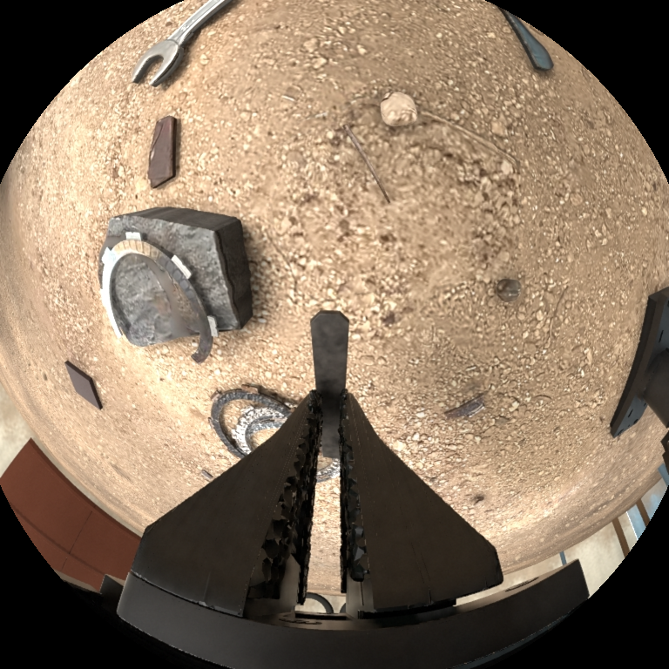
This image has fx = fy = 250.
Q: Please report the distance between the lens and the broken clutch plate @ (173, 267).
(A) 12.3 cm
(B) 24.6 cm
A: A
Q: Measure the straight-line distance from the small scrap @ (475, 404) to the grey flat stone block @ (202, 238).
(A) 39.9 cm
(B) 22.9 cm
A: B
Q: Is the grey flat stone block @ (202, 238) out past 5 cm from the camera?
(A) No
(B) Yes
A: B
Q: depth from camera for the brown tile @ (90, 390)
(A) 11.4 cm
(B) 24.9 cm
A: B
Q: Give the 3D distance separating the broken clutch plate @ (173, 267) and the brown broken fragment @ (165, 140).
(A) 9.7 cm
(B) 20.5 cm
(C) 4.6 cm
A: A
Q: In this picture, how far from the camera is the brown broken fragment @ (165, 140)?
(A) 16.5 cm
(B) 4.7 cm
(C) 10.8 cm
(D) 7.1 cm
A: C
